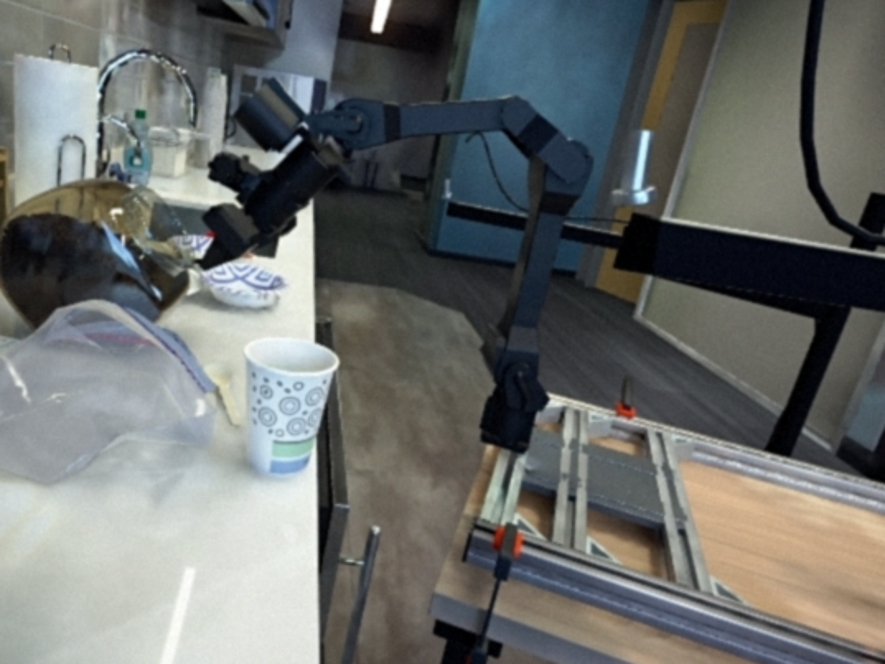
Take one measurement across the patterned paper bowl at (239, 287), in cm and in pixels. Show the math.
Physical span ≈ 13.6 cm
Edge pixels: (209, 285), (290, 285)
Apparent span = 290 − 209 = 81 px
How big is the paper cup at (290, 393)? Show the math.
Physical span ≈ 13.4 cm
Edge pixels: (290, 337), (290, 477)
Apparent span = 477 − 337 = 140 px
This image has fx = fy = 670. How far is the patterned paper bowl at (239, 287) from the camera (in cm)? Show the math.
Distance from the camera = focal length × physical span ÷ apparent span = 670 × 13.6 ÷ 81 = 112.5 cm
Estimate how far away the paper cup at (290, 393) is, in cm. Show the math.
Distance from the camera = focal length × physical span ÷ apparent span = 670 × 13.4 ÷ 140 = 64.1 cm
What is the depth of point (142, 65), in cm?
220.4
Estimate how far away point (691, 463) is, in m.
1.043
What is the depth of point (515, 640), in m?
0.643
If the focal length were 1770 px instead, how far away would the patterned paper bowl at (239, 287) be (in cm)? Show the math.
Distance from the camera = focal length × physical span ÷ apparent span = 1770 × 13.6 ÷ 81 = 297.2 cm
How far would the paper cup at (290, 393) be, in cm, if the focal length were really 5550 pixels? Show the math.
Distance from the camera = focal length × physical span ÷ apparent span = 5550 × 13.4 ÷ 140 = 531.2 cm
